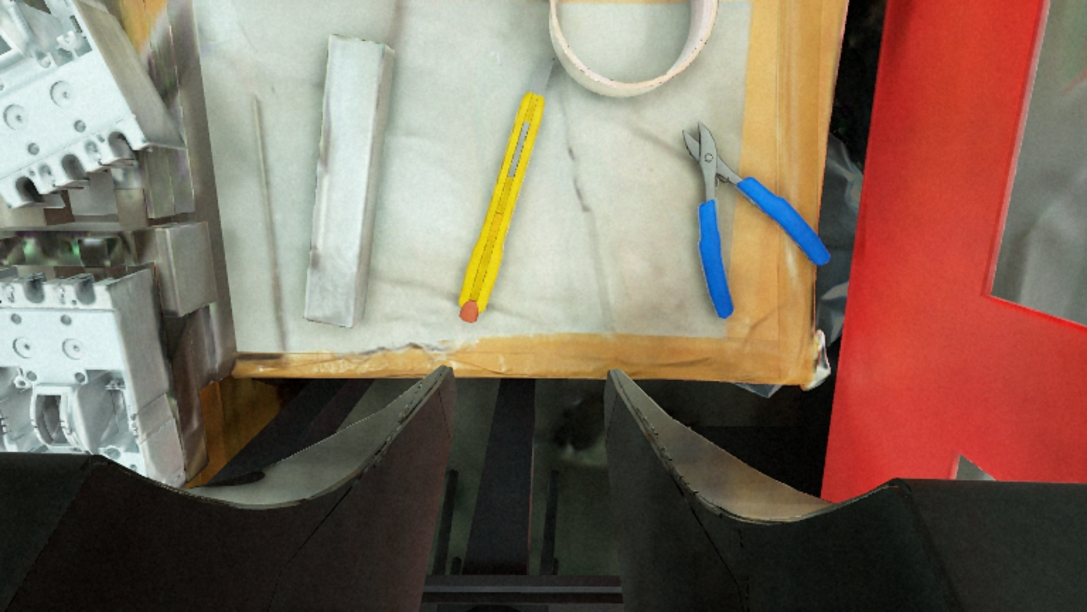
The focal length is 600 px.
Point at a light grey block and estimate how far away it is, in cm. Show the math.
Location: (358, 97)
Edges: (336, 325), (362, 39)
Span in pixels = sqrt((362 - 336)^2 + (325 - 39)^2) = 287 px
True span: about 16.9 cm
Depth = focal length * true span / span in pixels = 600 * 16.9 / 287 = 35.3 cm
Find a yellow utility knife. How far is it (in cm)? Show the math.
Location: (477, 291)
Edges: (472, 300), (550, 59)
Span in pixels = sqrt((550 - 472)^2 + (300 - 59)^2) = 253 px
True span: about 15.4 cm
Depth = focal length * true span / span in pixels = 600 * 15.4 / 253 = 36.5 cm
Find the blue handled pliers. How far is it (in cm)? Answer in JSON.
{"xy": [714, 250], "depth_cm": 37.7}
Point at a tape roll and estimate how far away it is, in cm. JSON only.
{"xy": [698, 37], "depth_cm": 32.2}
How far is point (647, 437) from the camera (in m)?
0.098
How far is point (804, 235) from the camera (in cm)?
37.5
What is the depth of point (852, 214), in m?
0.867
